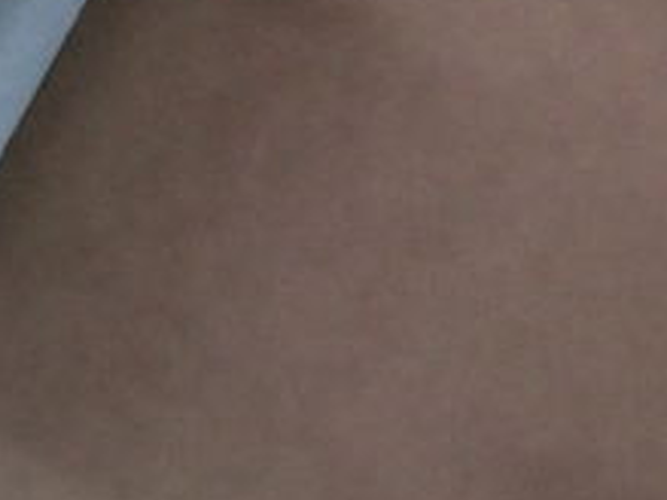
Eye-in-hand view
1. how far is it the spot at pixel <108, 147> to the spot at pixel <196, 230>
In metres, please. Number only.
0.017
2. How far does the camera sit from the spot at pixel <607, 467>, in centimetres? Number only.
26.5
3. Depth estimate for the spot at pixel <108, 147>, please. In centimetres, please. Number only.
25.7
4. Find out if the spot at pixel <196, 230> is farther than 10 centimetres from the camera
Yes.
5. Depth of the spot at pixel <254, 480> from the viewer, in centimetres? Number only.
28.1
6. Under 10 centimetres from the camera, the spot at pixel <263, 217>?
No.
